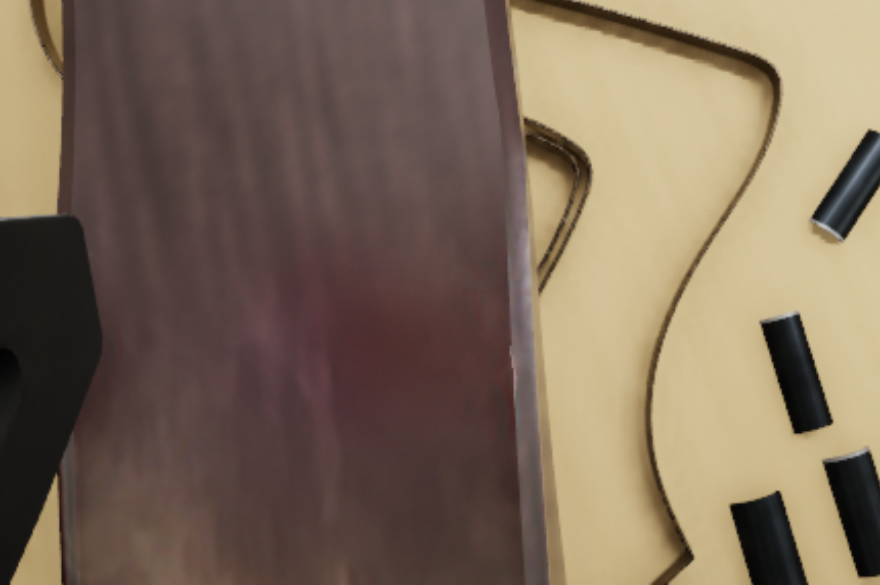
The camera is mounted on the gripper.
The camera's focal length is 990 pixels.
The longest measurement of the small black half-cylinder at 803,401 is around 2.4 centimeters.
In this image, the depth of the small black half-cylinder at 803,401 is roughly 20.4 centimeters.
